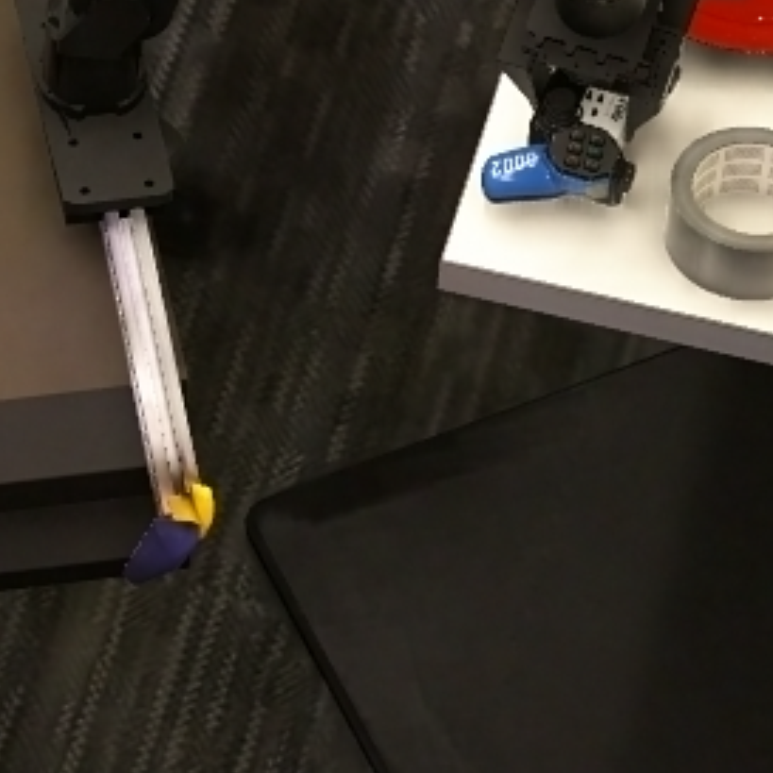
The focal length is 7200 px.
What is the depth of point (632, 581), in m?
5.223
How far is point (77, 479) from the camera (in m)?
4.331
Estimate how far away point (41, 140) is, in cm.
449.7
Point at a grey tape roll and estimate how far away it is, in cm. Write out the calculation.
Pixel: (714, 159)
Endpoints: (738, 299), (763, 127)
Apparent size = √((763 - 738)² + (299 - 127)²) = 174 px
Actual size ≈ 11.2 cm
Distance = focal length · actual size / apparent size = 7200 · 11.2 / 174 = 463.4 cm
